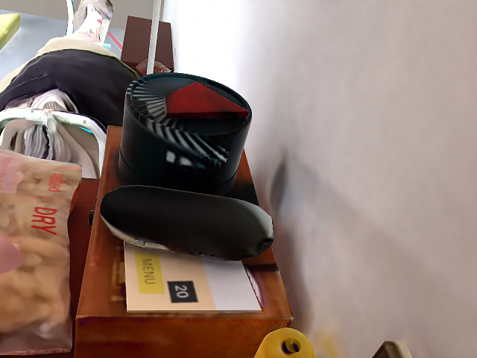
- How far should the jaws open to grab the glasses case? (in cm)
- 5.3 cm
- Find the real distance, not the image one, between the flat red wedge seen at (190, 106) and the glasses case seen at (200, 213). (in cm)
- 11.1 cm
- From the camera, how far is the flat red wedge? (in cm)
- 41.4 cm
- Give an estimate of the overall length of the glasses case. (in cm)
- 14.5 cm
